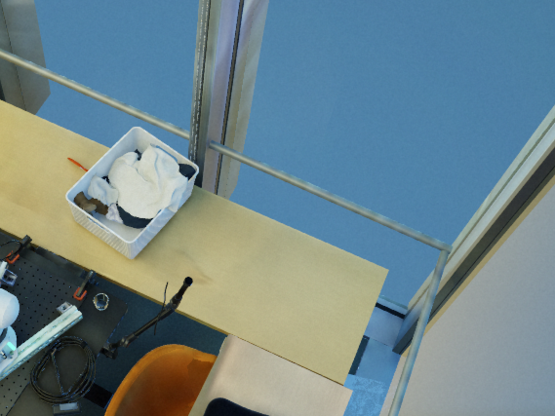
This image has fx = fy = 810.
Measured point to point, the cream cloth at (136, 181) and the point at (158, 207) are 12 cm apart.
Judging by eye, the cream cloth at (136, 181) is 274 cm from the camera.
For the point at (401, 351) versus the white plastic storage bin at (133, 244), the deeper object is the point at (401, 351).
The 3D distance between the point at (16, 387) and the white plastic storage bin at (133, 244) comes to 58 cm.
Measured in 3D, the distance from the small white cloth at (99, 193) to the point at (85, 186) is 5 cm.
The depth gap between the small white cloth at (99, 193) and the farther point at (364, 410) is 60 cm.
